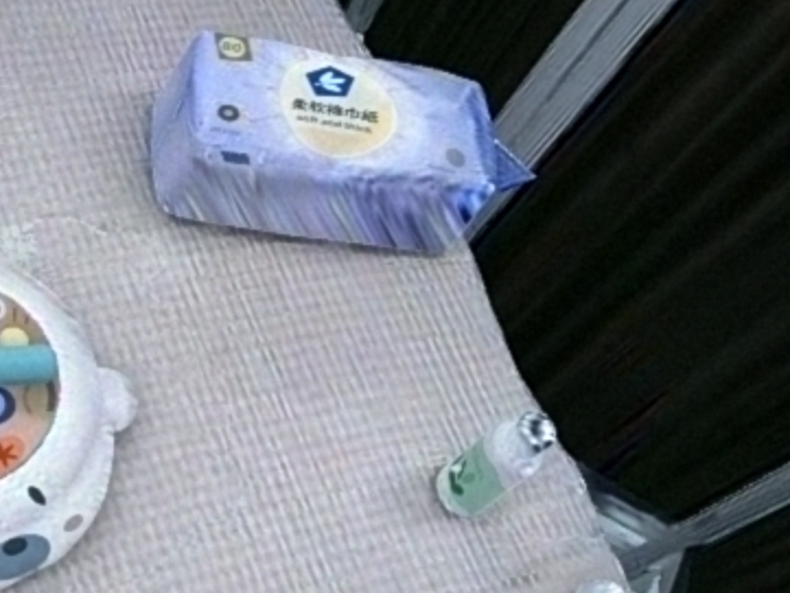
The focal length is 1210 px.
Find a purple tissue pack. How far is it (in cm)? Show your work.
Pixel: (311, 123)
Endpoints: (153, 118), (536, 177)
Span in pixels = √((536 − 153)² + (177 − 118)²) = 388 px
Physical span ≈ 27.0 cm
Distance = focal length × physical span / span in pixels = 1210 × 27.0 / 388 = 84.2 cm
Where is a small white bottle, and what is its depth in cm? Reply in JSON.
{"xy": [473, 467], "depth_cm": 77.0}
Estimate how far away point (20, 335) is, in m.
0.71
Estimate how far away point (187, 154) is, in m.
0.78
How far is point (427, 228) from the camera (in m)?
0.86
